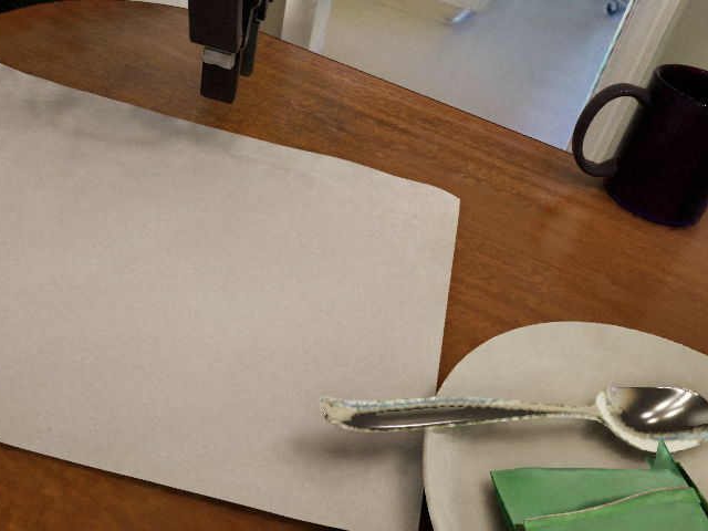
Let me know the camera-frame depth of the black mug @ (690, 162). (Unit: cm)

50.7 centimeters

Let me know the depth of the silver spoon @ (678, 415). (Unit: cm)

36.5 centimeters

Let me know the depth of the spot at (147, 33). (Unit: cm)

62.4 centimeters

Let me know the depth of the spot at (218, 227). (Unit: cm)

43.0 centimeters

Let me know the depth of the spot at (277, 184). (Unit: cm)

47.8 centimeters

